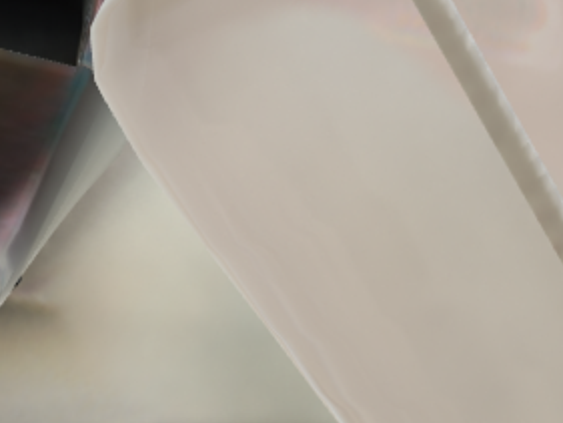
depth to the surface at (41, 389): 7.0 inches
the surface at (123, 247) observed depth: 7.1 inches
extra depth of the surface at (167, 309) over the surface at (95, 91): 2.9 inches
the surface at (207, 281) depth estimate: 7.2 inches
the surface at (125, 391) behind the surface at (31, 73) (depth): 3.0 inches
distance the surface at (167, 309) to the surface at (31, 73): 3.4 inches
